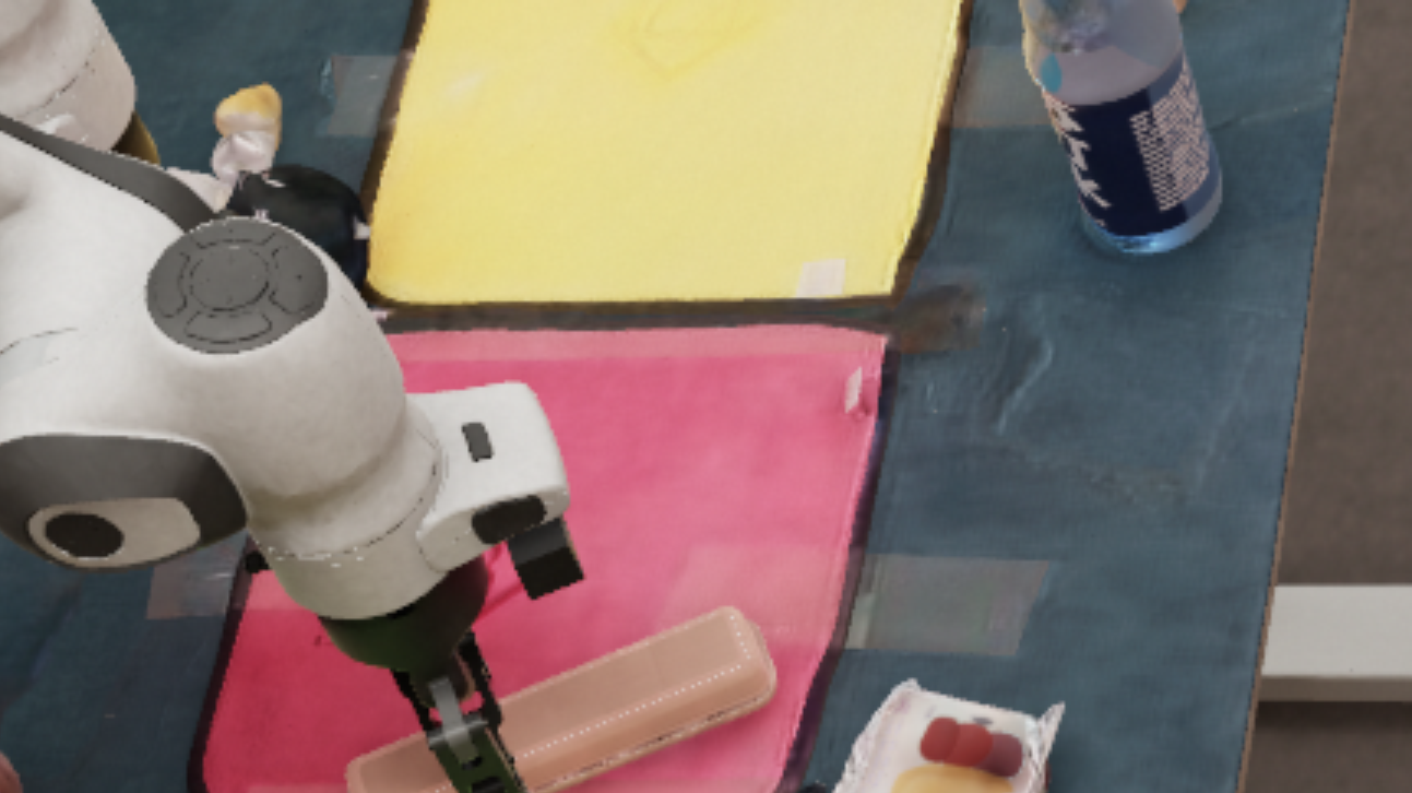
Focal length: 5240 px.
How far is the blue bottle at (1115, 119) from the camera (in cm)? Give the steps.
True span ~ 6.6 cm
Edge pixels: (1058, 135), (1198, 96)
Span in the image = sqrt((1198 - 1058)**2 + (135 - 96)**2) = 145 px
Depth = focal length * true span / span in the image = 5240 * 6.6 / 145 = 238.5 cm
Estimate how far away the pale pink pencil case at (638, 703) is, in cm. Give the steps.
True span ~ 5.0 cm
Edge pixels: (616, 649), (658, 749)
Span in the image = sqrt((658 - 616)**2 + (749 - 649)**2) = 108 px
Depth = focal length * true span / span in the image = 5240 * 5.0 / 108 = 242.6 cm
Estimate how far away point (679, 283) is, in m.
2.507
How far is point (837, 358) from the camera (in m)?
2.459
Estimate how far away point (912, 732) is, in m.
2.310
